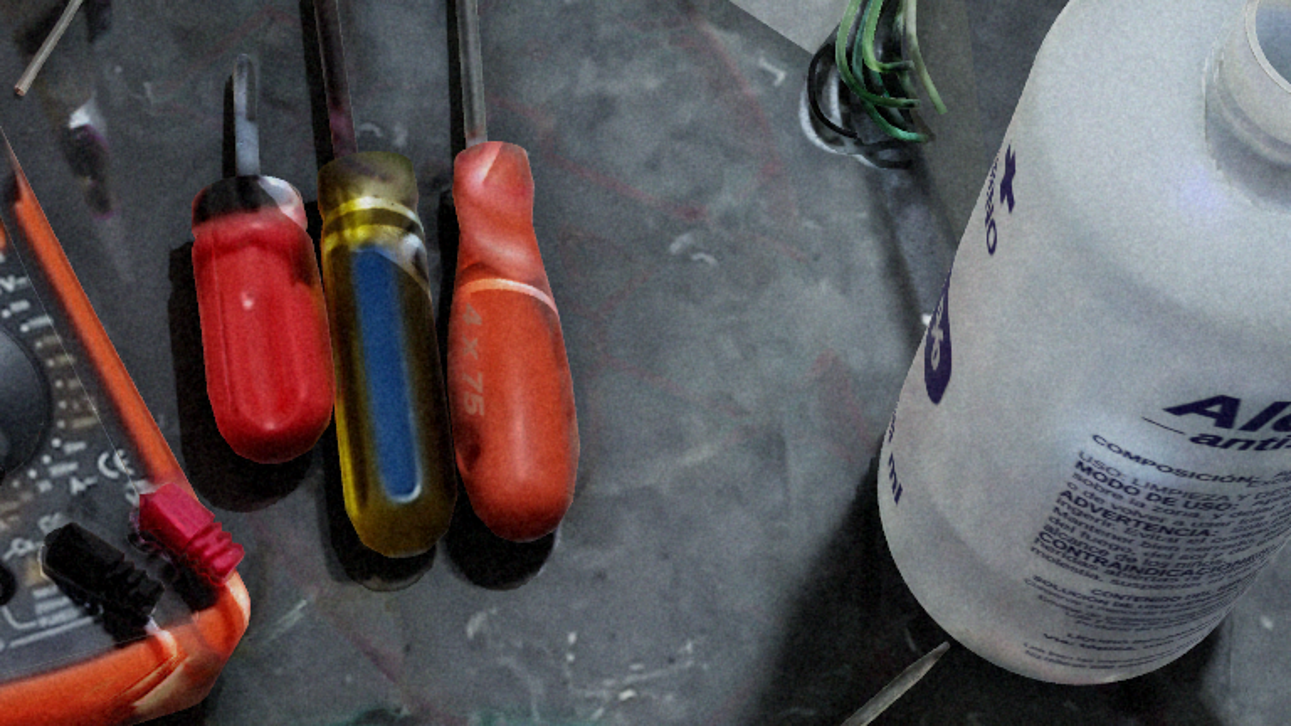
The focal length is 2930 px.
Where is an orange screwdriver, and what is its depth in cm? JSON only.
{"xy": [528, 372], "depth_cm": 65.0}
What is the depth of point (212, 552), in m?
0.61
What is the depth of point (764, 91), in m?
0.72
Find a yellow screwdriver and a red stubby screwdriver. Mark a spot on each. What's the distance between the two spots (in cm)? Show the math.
Yellow screwdriver: pixel (392, 476), depth ≈ 64.3 cm
Red stubby screwdriver: pixel (274, 308), depth ≈ 65.0 cm
Difference across the image ≈ 4.6 cm
Depth difference = 65.0 − 64.3 = 0.7 cm
Distance = √(difference across the image² + depth difference²) = √(4.6² + 0.7²) = 4.7 cm
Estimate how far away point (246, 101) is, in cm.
69.1
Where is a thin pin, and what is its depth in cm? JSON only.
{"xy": [31, 69], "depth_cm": 69.8}
